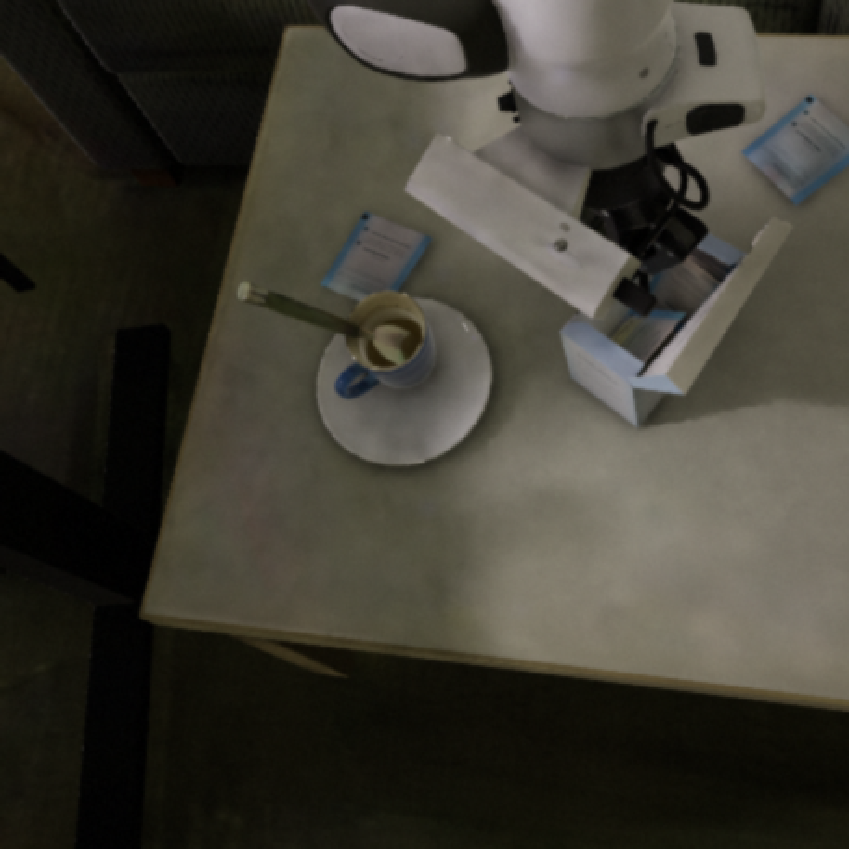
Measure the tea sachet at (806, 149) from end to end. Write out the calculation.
Actual size ≈ 6.7 cm
Edge pixels: (781, 118), (830, 178)
Size in the image = √((830 − 781)² + (178 − 118)²) = 77 px
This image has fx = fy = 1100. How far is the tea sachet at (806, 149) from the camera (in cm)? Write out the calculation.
Depth = focal length × actual size / size in the image = 1100 × 6.7 / 77 = 95.7 cm
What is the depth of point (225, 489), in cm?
87.6
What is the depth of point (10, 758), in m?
1.292
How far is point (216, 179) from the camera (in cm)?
155.7
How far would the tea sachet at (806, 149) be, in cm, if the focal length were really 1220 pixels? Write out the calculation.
Depth = focal length × actual size / size in the image = 1220 × 6.7 / 77 = 106.2 cm
